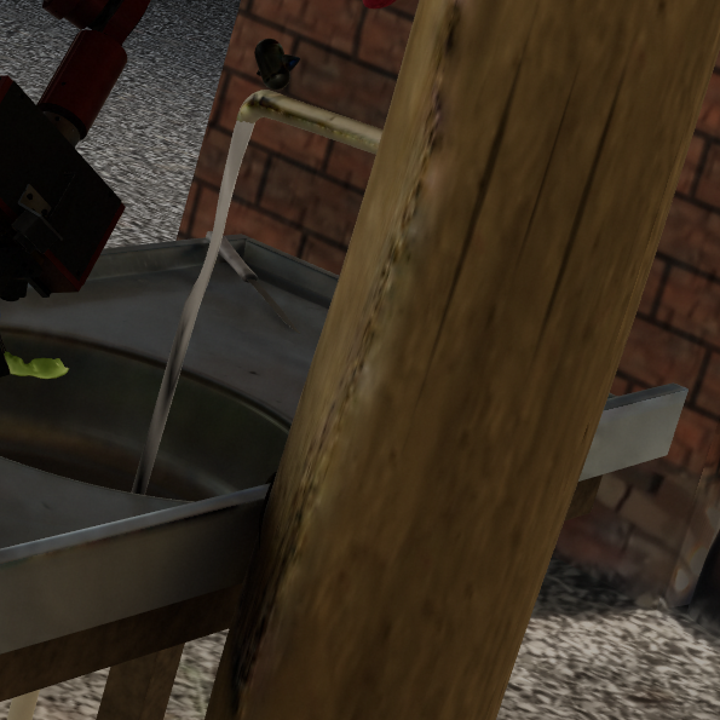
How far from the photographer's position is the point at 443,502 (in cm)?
200.3

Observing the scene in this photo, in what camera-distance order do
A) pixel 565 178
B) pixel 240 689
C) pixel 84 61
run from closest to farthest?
1. pixel 565 178
2. pixel 240 689
3. pixel 84 61

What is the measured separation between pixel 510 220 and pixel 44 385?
728mm

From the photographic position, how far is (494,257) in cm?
195.9

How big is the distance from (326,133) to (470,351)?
29.0 cm

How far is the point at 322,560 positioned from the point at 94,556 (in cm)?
17.2

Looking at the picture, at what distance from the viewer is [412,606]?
6.640ft

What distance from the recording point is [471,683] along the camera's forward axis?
6.774 ft

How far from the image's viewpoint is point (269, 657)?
2.067 meters

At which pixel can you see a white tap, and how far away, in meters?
(367, 138), 2.168 meters

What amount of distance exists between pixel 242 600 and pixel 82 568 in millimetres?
195

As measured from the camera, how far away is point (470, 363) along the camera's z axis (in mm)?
1977

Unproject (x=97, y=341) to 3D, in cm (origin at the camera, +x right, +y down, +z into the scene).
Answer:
(-22.6, -1.6, 257.3)

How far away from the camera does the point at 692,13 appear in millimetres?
1935

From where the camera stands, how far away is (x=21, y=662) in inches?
78.67

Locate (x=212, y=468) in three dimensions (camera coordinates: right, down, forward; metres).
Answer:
(-0.127, 0.093, 2.555)

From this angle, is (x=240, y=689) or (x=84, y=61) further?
(x=84, y=61)

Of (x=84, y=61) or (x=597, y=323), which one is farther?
(x=84, y=61)
